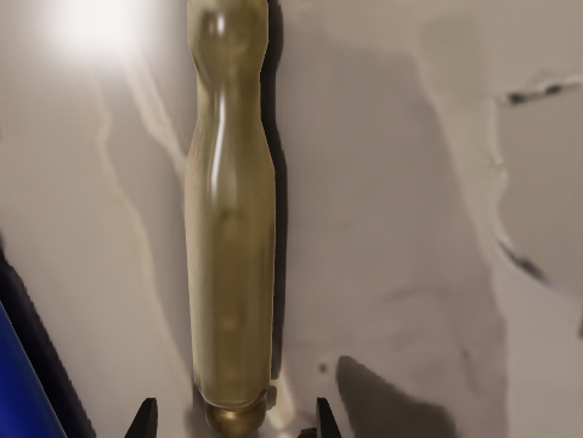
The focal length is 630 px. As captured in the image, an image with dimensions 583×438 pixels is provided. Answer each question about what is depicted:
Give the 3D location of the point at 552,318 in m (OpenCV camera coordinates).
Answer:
(0.053, 0.020, 0.130)

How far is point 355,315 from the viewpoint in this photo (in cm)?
12.9

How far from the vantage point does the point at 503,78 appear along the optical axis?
11.8 cm

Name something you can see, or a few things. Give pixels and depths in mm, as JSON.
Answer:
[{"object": "yellow clear handled screwdriver", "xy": [241, 358], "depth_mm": 114}]

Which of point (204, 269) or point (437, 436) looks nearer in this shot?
point (204, 269)

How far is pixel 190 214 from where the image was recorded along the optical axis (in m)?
0.111

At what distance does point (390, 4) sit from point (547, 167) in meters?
0.043

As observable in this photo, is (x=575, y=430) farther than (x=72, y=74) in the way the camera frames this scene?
Yes

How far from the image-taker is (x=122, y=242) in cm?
12.4

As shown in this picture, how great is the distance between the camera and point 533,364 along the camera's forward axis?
133 mm

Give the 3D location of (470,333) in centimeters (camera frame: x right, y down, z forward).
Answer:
(3.7, 2.4, 13.1)

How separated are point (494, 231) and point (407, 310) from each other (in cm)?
2.3

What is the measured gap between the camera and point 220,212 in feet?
0.349

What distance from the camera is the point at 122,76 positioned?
11.6 cm

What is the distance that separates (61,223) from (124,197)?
0.045 ft

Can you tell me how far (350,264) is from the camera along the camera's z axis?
126 mm
